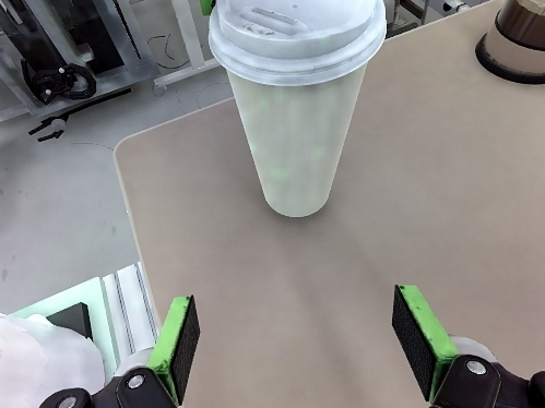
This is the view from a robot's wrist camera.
What's the depth of the spot at pixel (477, 96) in this frame? In centimetres, please. -> about 39.5 centimeters
The spot at pixel (387, 109) and the spot at pixel (122, 28): which one is nearer to the camera? -> the spot at pixel (387, 109)
Depth ordering question: the spot at pixel (169, 186) in front of the spot at pixel (358, 337) relative to the camera? -> no
Estimate depth: the spot at pixel (98, 66). In centimetres, please. -> about 159.9 centimeters
